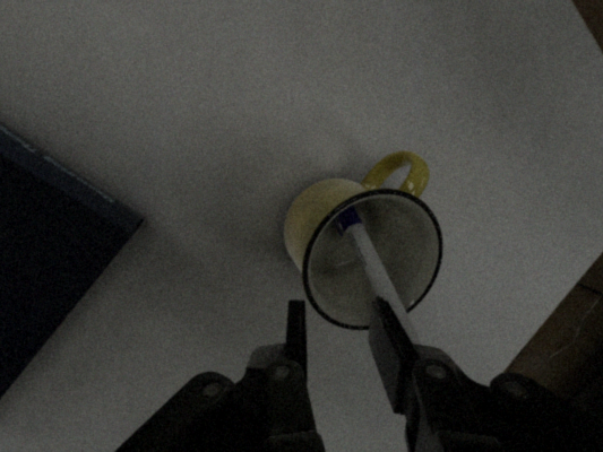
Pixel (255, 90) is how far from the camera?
8.7 inches

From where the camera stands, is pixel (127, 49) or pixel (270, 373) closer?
pixel (270, 373)

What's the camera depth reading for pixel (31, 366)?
9.3 inches

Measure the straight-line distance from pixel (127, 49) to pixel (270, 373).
8.8 inches

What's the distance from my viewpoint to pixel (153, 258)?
9.3 inches

